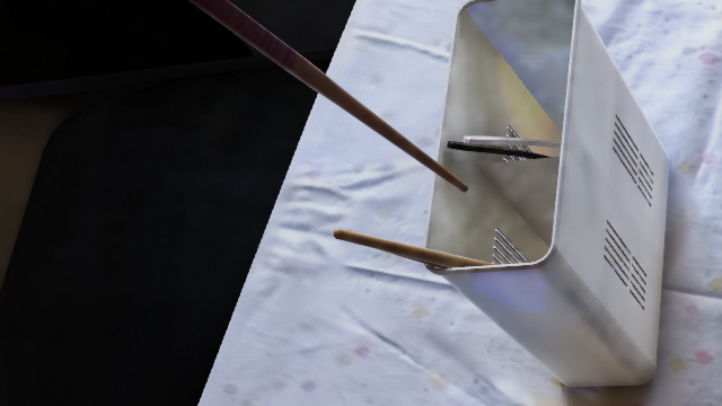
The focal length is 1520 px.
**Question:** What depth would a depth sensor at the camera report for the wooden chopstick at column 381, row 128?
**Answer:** 2.0 ft.

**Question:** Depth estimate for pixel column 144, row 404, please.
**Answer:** 6.3 ft.

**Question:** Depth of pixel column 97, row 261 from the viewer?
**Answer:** 6.7 ft.

